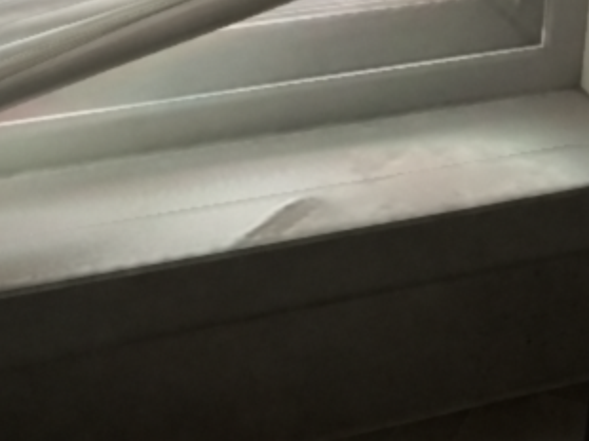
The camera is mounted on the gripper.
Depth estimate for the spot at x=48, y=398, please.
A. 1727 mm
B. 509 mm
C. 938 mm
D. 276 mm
B
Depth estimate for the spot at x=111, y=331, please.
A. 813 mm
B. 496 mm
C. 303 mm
B
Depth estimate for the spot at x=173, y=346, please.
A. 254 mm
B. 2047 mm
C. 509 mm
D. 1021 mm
C
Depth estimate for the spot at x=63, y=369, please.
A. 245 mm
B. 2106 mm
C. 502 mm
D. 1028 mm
C
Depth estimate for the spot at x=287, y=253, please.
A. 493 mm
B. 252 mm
A
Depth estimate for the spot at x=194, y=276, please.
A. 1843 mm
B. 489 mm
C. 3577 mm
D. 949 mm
B
